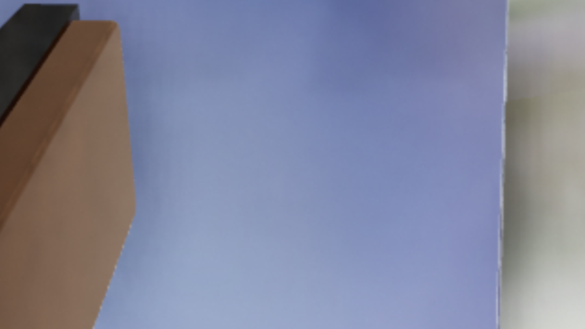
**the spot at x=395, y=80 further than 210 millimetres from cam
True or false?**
false

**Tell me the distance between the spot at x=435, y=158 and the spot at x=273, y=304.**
around 19 millimetres

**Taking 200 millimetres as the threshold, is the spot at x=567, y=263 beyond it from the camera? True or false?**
false

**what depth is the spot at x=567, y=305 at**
around 103 millimetres

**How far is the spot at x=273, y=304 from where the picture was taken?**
around 102 millimetres

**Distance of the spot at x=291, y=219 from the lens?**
around 100 millimetres

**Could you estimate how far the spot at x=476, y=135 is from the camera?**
around 95 millimetres

